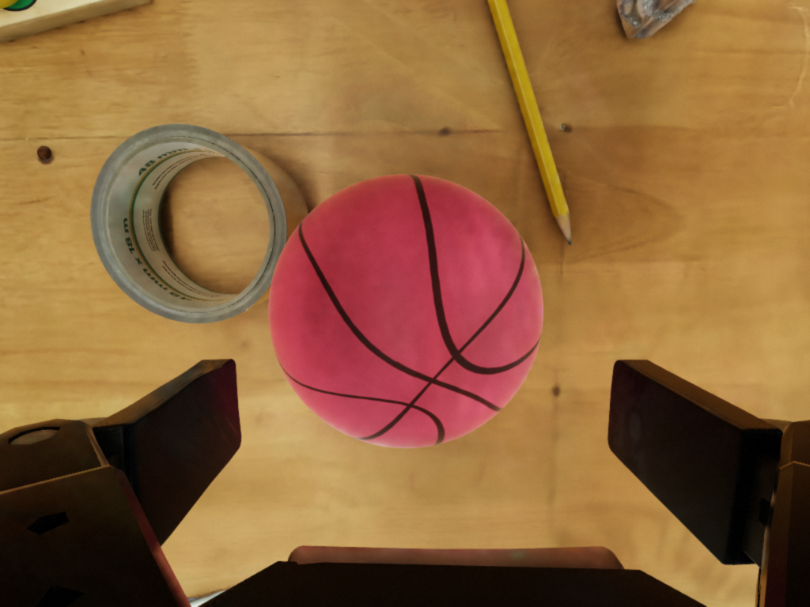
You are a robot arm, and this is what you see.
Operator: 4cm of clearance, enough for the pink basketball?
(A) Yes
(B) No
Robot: B
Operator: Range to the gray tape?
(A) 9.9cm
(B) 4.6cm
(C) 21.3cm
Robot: C
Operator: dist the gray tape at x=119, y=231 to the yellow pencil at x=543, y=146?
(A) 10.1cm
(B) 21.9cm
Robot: B
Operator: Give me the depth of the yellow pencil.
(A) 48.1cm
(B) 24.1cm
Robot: B
